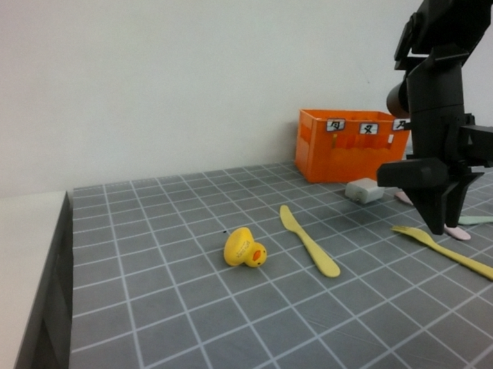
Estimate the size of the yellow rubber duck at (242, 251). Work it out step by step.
Real size ≈ 4.7 cm
Endpoints: (229, 236), (255, 267)
Apparent size = sqrt((255 - 229)^2 + (267 - 236)^2) = 40 px
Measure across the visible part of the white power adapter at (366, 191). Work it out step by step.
Real size ≈ 6.7 cm
Endpoints: (346, 185), (382, 196)
Apparent size = sqrt((382 - 346)^2 + (196 - 185)^2) = 38 px
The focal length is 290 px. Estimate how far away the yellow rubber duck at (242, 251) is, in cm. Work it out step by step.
Depth = focal length * real size / apparent size = 290 * 4.7 / 40 = 34.1 cm
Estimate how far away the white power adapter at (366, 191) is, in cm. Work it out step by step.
Depth = focal length * real size / apparent size = 290 * 6.7 / 38 = 51.1 cm
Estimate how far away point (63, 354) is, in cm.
56.6
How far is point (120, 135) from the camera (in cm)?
52.7
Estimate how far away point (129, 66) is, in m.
0.493
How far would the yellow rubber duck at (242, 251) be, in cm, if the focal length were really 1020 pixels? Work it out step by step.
Depth = focal length * real size / apparent size = 1020 * 4.7 / 40 = 119.8 cm
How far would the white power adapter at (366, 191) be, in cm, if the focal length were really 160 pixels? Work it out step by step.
Depth = focal length * real size / apparent size = 160 * 6.7 / 38 = 28.2 cm
